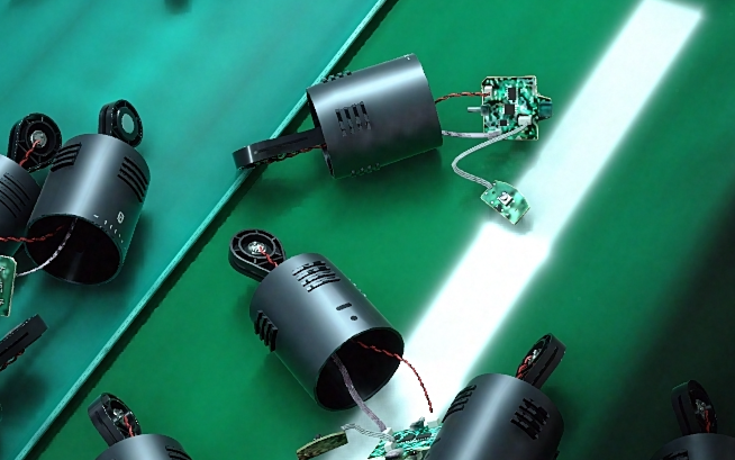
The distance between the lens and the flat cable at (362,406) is 1.095 m.
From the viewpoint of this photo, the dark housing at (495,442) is 1.024 m away.
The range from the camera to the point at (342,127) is 1.181 m.
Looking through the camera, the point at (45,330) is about 1.111 m away.
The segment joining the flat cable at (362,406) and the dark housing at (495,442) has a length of 0.096 m.
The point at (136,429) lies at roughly 1.098 m from the camera.
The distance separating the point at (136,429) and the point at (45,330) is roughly 0.072 m.
